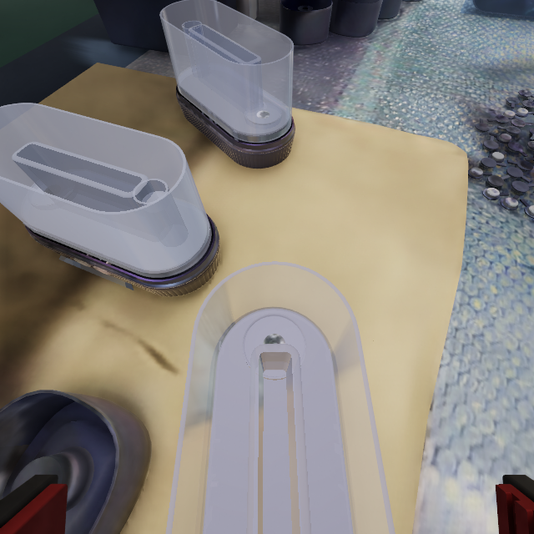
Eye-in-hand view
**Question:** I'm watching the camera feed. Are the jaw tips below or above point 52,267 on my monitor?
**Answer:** The jaw tips appear below point 52,267 in the photo.

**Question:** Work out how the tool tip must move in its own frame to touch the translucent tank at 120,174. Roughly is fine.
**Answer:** Go 10 centimetres to the left, 12 centimetres up and 10 centimetres forward.

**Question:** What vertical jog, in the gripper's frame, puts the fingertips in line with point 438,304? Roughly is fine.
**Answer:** Nudge it 4 centimetres up.

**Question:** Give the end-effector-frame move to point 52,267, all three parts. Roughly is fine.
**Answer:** The move is 19 centimetres to the left, 7 centimetres up and 16 centimetres forward.

